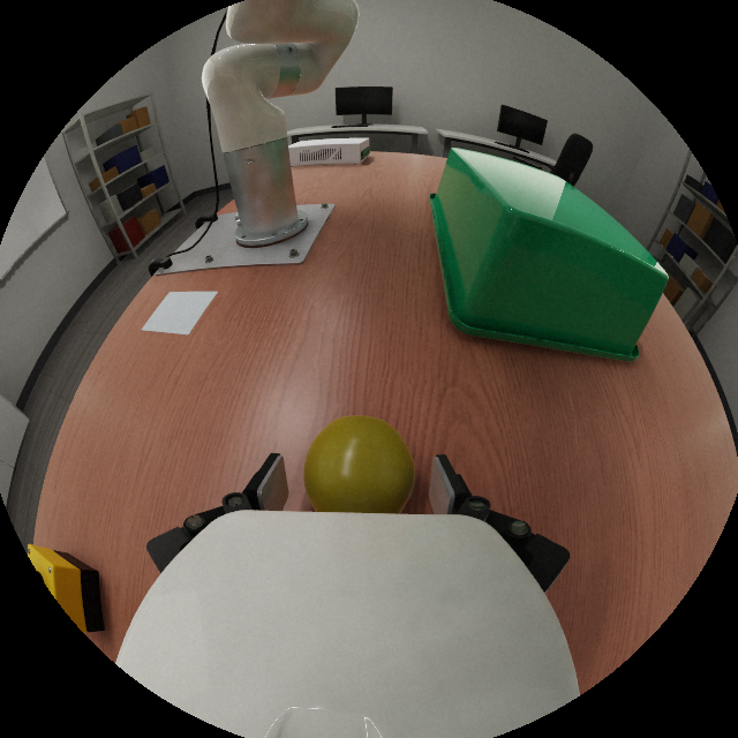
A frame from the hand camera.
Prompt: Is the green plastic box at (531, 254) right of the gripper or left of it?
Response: right

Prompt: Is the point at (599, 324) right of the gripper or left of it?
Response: right

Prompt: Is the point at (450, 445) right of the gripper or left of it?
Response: right

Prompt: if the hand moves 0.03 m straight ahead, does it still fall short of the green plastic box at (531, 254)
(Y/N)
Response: Y

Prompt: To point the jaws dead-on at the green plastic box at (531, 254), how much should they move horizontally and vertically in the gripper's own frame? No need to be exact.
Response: right 0.15 m, up 0.15 m

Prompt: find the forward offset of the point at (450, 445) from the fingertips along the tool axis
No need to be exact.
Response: ~0.04 m

